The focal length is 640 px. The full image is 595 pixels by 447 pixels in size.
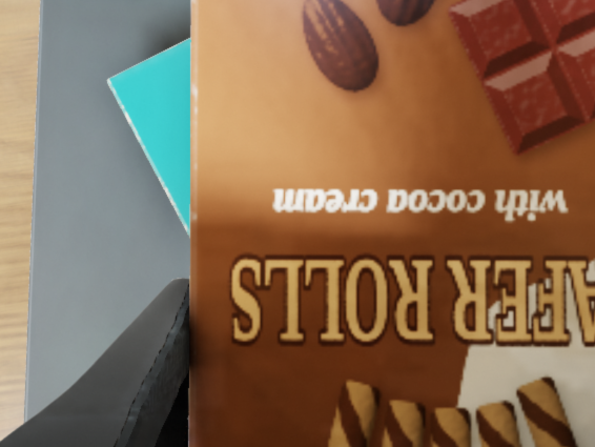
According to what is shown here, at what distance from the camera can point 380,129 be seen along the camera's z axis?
0.303ft

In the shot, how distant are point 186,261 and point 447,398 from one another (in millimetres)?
146

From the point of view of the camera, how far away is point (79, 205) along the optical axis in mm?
225

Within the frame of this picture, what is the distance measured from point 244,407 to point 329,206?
3.1 cm

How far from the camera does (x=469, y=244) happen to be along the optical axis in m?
0.092

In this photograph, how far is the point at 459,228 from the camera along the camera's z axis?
3.62 inches

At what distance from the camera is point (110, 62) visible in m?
0.230

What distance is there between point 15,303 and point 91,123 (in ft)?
0.396

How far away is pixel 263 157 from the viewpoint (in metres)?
0.092

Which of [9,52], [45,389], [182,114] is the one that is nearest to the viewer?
[182,114]

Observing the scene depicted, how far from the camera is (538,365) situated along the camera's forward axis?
0.091m

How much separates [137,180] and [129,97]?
0.145 feet

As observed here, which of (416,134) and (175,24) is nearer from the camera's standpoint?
(416,134)

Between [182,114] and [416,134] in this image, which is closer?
[416,134]

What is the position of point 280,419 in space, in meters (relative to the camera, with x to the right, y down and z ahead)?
(-0.002, 0.028, 0.092)

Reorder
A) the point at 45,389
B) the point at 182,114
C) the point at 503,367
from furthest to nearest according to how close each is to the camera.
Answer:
the point at 45,389
the point at 182,114
the point at 503,367

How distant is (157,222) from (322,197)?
0.143m

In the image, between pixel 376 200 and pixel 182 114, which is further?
pixel 182 114

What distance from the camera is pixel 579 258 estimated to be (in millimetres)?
92

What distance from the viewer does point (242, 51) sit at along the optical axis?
93 mm

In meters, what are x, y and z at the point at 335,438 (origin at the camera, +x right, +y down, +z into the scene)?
(0.005, 0.030, 0.091)

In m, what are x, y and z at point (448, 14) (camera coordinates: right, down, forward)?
(0.022, -0.030, 0.093)
